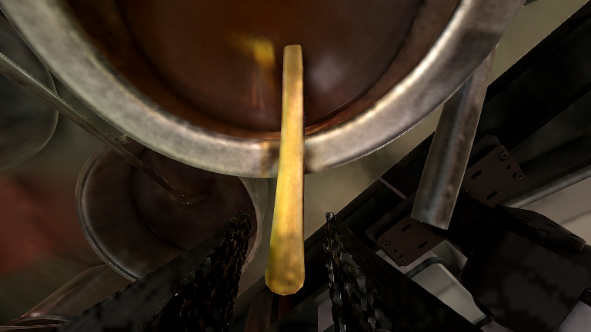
Prompt: Is the spot at pixel <358, 147> at a shallower depth than the steel saucepan at <460, 127>? True or false?
Response: True.

Prompt: Is the spot at pixel <409, 203> at a shallower depth than the ladle at <24, 79>? True or false?
Response: False.

Prompt: Is the spot at pixel <170, 214> at a shallower depth than the spot at pixel <546, 85>? True or false?
Response: True.

Prompt: Is the spot at pixel <318, 276> at a shallower depth than the spot at pixel <493, 183>? True or false?
Response: False.

Prompt: What's the depth of the spot at pixel <13, 247> in this frame? Roughly is fine.
Response: Around 0.30 m.

